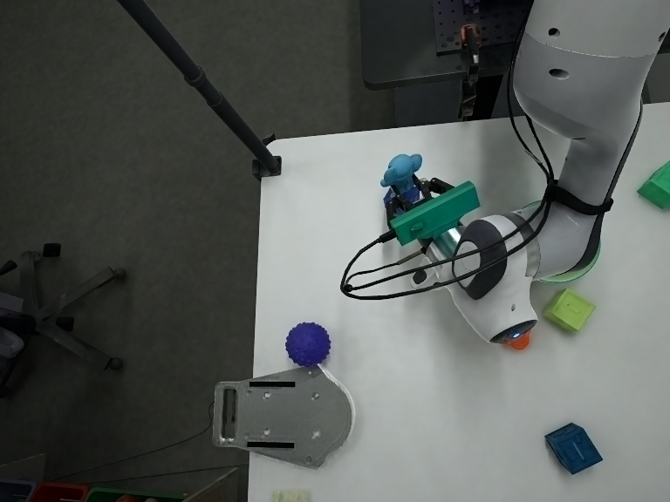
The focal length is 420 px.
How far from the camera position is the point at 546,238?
0.515 metres

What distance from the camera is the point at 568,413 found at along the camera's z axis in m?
0.744

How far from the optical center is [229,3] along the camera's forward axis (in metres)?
2.056

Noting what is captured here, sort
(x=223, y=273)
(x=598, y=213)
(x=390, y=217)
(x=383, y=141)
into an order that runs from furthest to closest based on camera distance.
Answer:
1. (x=223, y=273)
2. (x=383, y=141)
3. (x=390, y=217)
4. (x=598, y=213)

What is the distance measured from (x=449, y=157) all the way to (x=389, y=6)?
340mm

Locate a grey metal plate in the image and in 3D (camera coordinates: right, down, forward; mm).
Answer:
[295,416], at (-76, 318, 813)

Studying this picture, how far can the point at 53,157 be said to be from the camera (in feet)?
6.730

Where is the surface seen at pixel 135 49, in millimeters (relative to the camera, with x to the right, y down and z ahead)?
(-995, -1008, 2105)

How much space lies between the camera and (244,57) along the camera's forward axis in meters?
1.964

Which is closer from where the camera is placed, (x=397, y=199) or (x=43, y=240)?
(x=397, y=199)

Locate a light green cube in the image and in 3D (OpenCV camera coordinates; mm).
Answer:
[567,302], at (405, 90, 735)

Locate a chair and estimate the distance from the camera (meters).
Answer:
(31, 319), 1.666 meters

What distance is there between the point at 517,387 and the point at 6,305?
1558 mm

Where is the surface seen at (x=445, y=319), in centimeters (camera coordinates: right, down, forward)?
(21.4, 13.3, 82.0)

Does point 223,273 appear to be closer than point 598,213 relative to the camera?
No

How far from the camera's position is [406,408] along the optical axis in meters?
0.797

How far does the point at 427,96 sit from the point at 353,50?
526mm

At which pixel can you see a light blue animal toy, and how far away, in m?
(404,172), 0.727 m

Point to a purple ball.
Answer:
(310,340)

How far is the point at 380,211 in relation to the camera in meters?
0.894

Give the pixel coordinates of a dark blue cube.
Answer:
(575, 450)

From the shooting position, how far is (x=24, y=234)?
6.500ft

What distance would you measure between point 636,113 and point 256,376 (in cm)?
75.3
